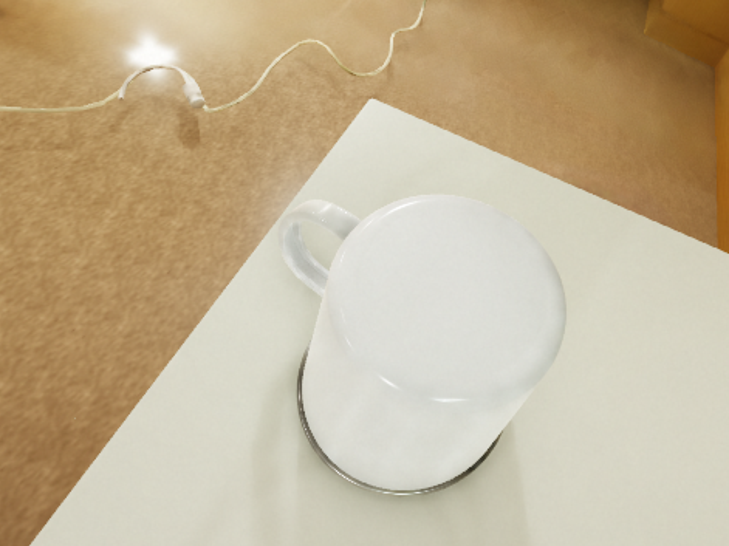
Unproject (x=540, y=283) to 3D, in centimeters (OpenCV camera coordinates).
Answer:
(6.7, 0.4, 19.9)

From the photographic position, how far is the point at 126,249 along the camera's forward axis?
1.186 m

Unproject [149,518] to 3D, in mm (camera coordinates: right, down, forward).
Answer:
(-68, 84, 240)

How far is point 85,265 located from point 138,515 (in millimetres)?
1004

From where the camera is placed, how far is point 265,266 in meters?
0.296

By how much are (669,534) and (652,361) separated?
0.085m

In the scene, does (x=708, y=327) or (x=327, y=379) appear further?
(x=708, y=327)

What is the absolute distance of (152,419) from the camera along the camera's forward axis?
0.845 feet

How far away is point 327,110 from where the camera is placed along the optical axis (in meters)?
1.439

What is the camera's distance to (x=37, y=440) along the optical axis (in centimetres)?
101.4

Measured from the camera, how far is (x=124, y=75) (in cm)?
141.6

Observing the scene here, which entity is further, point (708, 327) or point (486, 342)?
point (708, 327)

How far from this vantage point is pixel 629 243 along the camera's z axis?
1.072 feet

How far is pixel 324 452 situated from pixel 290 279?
0.085m

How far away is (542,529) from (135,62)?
1.464 meters

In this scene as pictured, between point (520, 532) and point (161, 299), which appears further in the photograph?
point (161, 299)

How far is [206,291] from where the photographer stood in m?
1.156
